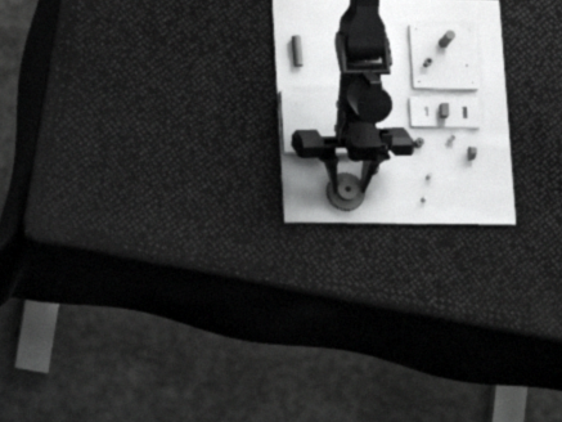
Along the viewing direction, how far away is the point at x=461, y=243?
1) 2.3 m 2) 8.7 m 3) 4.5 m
3) 4.5 m
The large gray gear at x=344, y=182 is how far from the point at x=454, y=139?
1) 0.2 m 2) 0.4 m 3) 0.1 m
1) 0.2 m
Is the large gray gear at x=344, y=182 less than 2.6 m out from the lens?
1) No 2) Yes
1) No
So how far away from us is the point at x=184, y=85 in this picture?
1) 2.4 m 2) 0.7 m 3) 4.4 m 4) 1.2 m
3) 4.4 m
